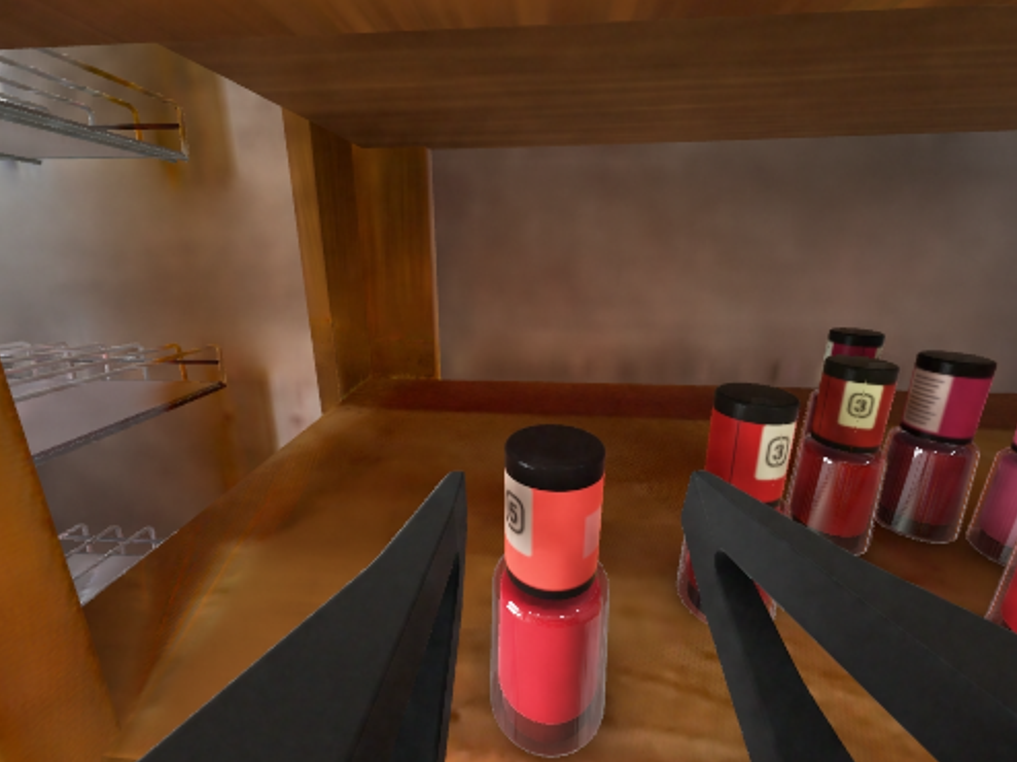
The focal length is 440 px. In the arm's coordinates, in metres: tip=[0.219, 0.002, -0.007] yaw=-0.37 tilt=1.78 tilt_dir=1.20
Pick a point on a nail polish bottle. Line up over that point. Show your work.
Nail polish bottle: pixel (929, 478)
Spot straight below the gripper: (571, 588)
Error right in the picture ≈ 0.149 m
Error up in the picture ≈ 0.072 m
Picture right, in the arm's axes = (cos(yaw), sin(yaw)) = (cos(-0.37), sin(-0.37)) = (0.932, -0.362)
Picture up, in the arm's axes = (-sin(yaw), cos(yaw)) = (0.362, 0.932)
Move = error right × picture right + error up × picture up = 0.149 × (0.932, -0.362) + 0.072 × (0.362, 0.932) = (0.165, 0.013) m
Target = tip + move = (0.219, 0.002) + (0.165, 0.013) = (0.384, 0.015) m
Distance to move = √(0.165² + 0.013²) = 0.166 m
Lined up before moving (within 0.02 m)? 0.166 ≥ 0.02, so no
